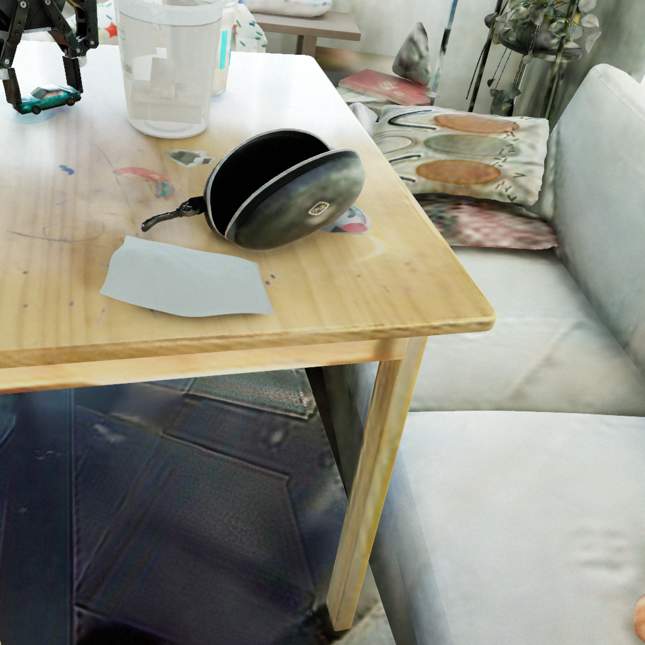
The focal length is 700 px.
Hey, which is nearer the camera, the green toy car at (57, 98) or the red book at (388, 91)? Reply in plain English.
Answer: The green toy car is closest.
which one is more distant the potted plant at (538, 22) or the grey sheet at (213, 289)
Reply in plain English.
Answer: It would be the potted plant.
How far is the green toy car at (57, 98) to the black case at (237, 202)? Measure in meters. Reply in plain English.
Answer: Around 0.266 m.
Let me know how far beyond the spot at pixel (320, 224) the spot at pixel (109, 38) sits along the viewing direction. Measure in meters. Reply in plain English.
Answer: 1.228 m, approximately.
